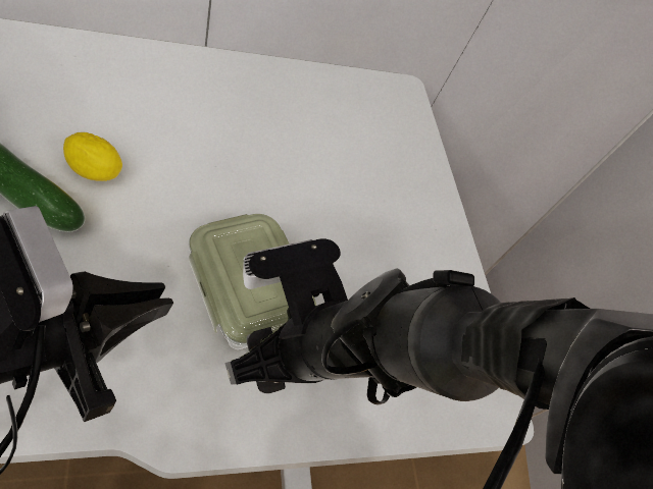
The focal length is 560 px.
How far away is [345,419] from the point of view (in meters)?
0.57

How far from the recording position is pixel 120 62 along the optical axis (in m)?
0.76

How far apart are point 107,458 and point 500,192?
1.01 meters

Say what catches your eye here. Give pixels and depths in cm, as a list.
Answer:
- yellow lemon [96,155]: 61.7 cm

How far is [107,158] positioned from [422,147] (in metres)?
0.45

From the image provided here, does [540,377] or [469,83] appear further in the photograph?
[469,83]

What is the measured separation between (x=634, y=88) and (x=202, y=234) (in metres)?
0.84

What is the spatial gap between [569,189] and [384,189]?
2.212 ft

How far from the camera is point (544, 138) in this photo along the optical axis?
3.592ft

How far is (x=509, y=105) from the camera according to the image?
101.1cm

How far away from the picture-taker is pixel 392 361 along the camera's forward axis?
0.30 m

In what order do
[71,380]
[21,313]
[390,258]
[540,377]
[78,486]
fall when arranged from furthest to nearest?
[78,486], [390,258], [71,380], [21,313], [540,377]

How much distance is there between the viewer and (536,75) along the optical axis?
956 millimetres

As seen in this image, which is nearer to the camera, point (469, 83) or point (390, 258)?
point (390, 258)

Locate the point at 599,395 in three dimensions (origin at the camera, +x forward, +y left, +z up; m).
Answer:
(0.125, -0.061, -0.034)

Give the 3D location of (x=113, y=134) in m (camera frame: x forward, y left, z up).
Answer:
(0.693, 0.265, 0.136)

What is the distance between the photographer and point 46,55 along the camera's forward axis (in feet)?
2.41

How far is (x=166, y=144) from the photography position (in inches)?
27.86
